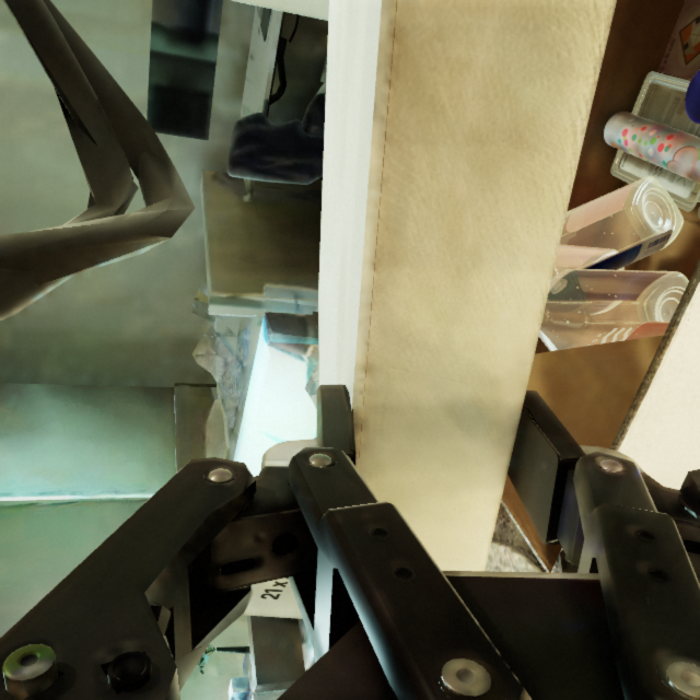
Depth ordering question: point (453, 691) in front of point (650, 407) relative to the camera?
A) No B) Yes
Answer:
B
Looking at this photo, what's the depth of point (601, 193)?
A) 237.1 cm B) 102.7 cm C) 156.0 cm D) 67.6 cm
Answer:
D
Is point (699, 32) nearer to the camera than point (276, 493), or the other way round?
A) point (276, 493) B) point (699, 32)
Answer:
A
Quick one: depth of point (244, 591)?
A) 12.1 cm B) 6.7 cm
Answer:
A
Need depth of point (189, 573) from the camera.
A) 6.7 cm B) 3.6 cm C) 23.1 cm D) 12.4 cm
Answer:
D
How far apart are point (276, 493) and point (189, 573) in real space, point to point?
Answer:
2.3 cm
